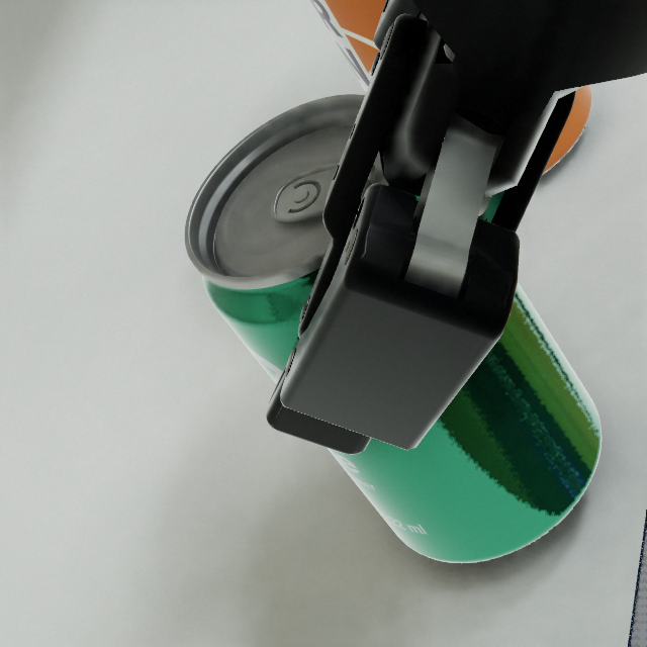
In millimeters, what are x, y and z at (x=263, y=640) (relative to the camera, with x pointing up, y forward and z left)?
(-80, 463, 15)

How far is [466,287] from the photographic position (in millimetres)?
298

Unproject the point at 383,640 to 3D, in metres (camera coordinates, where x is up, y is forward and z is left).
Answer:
(-0.076, 0.445, -0.015)

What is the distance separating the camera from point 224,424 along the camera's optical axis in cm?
52.3

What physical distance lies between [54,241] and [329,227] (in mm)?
295

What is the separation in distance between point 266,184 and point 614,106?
0.170m

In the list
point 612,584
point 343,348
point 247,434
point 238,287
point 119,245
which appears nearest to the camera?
point 343,348

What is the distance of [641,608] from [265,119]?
0.824ft

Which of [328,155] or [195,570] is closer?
[328,155]

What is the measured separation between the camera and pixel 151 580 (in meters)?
0.495

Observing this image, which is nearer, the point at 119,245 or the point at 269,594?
the point at 269,594

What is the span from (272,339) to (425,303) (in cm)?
9.0

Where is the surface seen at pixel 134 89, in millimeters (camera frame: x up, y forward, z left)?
(84, 664, 68)

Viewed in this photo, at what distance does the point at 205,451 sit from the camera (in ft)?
1.704

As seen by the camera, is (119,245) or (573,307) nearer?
(573,307)

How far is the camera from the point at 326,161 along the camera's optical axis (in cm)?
39.4

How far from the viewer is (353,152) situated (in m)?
0.337

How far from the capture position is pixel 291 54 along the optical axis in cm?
63.2

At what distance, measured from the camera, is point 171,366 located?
1.808ft

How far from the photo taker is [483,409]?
39.9 cm

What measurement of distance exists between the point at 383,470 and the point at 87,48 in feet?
1.107

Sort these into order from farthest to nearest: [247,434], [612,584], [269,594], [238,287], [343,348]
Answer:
[247,434] > [269,594] > [612,584] > [238,287] > [343,348]

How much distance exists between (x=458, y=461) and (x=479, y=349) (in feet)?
0.346
